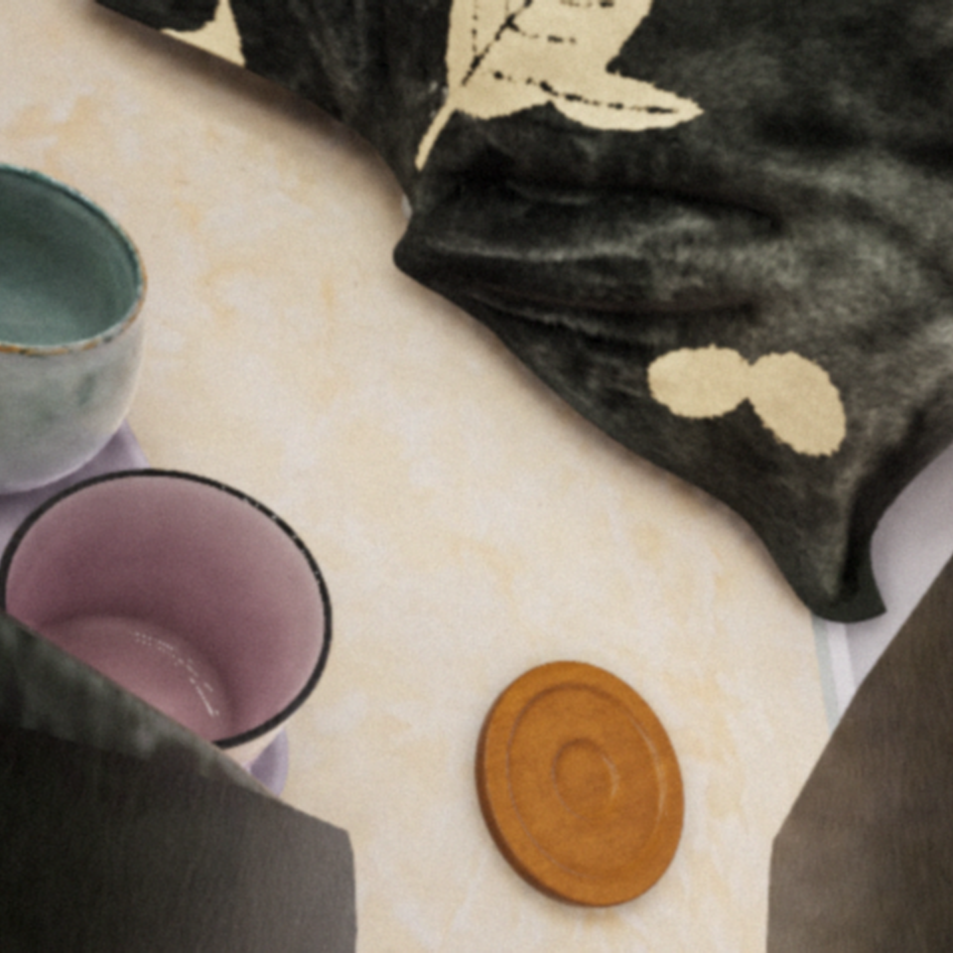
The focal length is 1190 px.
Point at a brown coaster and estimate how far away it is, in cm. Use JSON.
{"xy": [580, 803], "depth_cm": 53.3}
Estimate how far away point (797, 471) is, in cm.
62.1
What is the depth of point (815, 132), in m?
0.493
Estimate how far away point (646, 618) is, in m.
0.618
